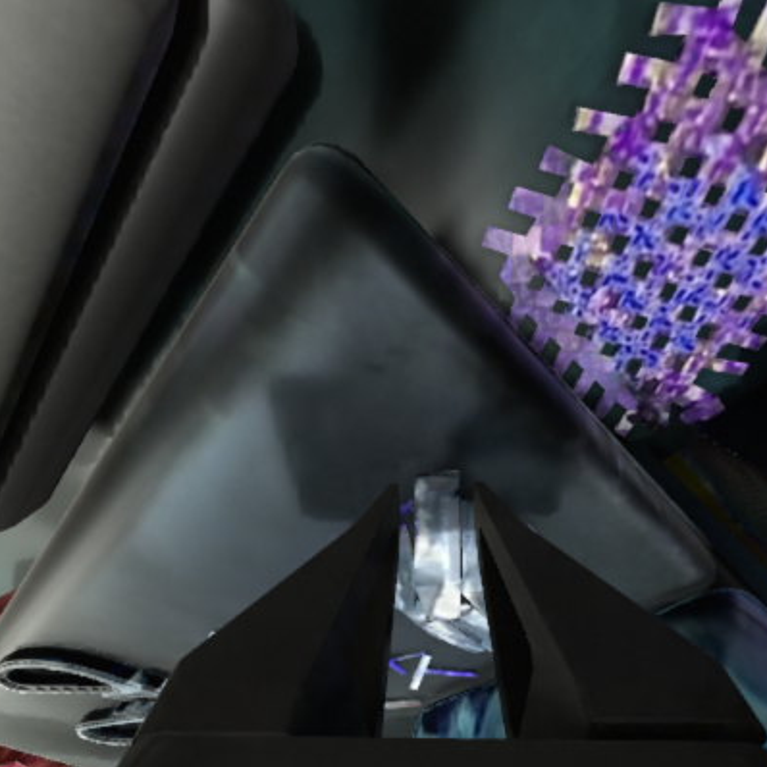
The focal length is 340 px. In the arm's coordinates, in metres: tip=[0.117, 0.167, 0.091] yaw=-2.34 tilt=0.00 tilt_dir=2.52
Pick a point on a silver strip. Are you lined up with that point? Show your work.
Silver strip: pixel (432, 563)
Where the gripper would land: (435, 474)
Offset right in the picture ≈ -0.003 m
Offset up in the picture ≈ -0.047 m
Picture right, in the arm's axes = (cos(yaw), sin(yaw)) = (cos(-2.34), sin(-2.34)) = (-0.696, -0.718)
Picture up, in the arm's axes = (-sin(yaw), cos(yaw)) = (0.718, -0.696)
Move = offset right × picture right + offset up × picture up = -0.003 × (-0.696, -0.718) + (-0.047) × (0.718, -0.696) = (-0.032, 0.035) m
New position = tip + move = (0.117, 0.167) + (-0.032, 0.035) = (0.085, 0.202) m
Distance to move = √((-0.032)² + 0.035²) = 0.047 m
Lined up (within 0.02 m)? 0.047 ≥ 0.02, so no
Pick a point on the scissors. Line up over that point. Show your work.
Scissors: pixel (16, 675)
Where the gripper would land: (435, 474)
Offset right in the picture ≈ -0.263 m
Offset up in the picture ≈ -0.149 m
Picture right, in the arm's axes = (cos(yaw), sin(yaw)) = (cos(-2.34), sin(-2.34)) = (-0.696, -0.718)
Picture up, in the arm's axes = (-sin(yaw), cos(yaw)) = (0.718, -0.696)
Move = offset right × picture right + offset up × picture up = -0.263 × (-0.696, -0.718) + (-0.149) × (0.718, -0.696) = (0.076, 0.293) m
New position = tip + move = (0.117, 0.167) + (0.076, 0.293) = (0.193, 0.460) m
Distance to move = √(0.076² + 0.293²) = 0.303 m
Lined up to begin with (within 0.02 m)? 0.303 ≥ 0.02, so no
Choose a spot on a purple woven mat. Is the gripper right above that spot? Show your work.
Purple woven mat: pixel (706, 33)
Where the gripper would land: (435, 474)
Offset right in the picture ≈ 0.180 m
Offset up in the picture ≈ 0.184 m
Picture right, in the arm's axes = (cos(yaw), sin(yaw)) = (cos(-2.34), sin(-2.34)) = (-0.696, -0.718)
Picture up, in the arm's axes = (-sin(yaw), cos(yaw)) = (0.718, -0.696)
Move = offset right × picture right + offset up × picture up = 0.180 × (-0.696, -0.718) + 0.184 × (0.718, -0.696) = (0.007, -0.257) m
New position = tip + move = (0.117, 0.167) + (0.007, -0.257) = (0.124, -0.090) m
Distance to move = √(0.007² + (-0.257)²) = 0.257 m
Lined up (within 0.02 m)? 0.257 ≥ 0.02, so no
